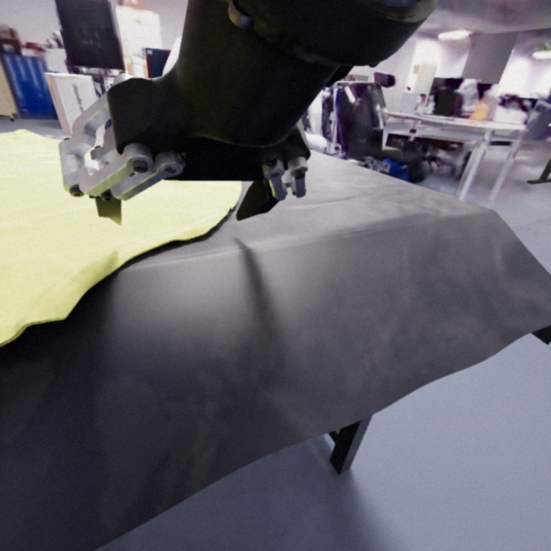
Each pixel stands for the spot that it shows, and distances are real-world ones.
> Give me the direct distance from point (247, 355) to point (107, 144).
14.3 cm
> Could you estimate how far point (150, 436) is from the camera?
15.9 cm
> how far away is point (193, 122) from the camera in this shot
10.7 cm
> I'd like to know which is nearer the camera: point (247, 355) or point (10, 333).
point (10, 333)
